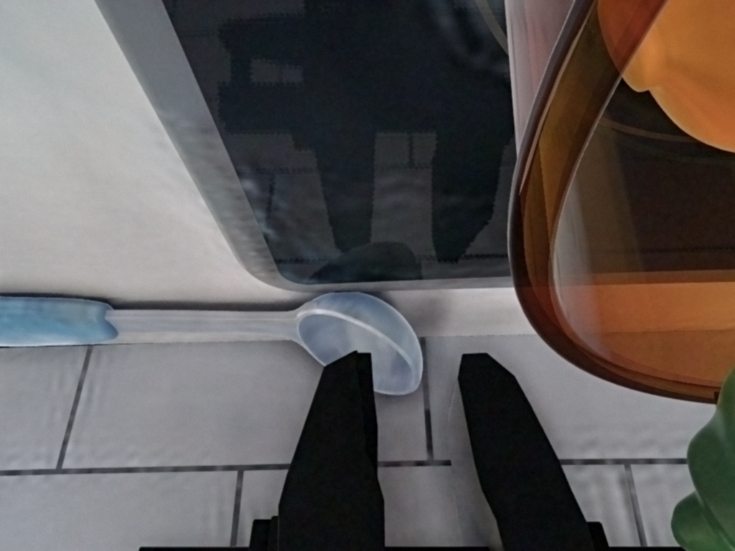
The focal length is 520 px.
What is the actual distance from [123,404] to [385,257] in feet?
0.309

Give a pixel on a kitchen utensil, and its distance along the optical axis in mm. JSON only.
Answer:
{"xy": [87, 323], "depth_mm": 125}

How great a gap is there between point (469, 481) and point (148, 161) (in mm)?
81

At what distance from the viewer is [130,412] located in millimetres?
147

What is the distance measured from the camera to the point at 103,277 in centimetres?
12.1

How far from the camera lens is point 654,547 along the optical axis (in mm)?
91

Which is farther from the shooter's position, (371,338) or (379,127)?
(371,338)

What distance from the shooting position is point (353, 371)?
106 mm

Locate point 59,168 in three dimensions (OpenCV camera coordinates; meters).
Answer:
(-0.052, -0.018, 0.088)

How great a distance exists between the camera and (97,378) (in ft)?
0.501

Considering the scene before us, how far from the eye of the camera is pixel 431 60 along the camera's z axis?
6.4 centimetres

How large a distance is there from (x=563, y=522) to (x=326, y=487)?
0.129ft

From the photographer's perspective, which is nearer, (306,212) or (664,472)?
(306,212)

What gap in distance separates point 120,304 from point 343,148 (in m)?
0.086

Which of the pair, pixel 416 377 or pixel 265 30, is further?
pixel 416 377

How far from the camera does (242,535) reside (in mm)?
131

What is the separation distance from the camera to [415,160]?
0.262ft

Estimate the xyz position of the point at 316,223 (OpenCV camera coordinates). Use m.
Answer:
(-0.009, -0.009, 0.094)
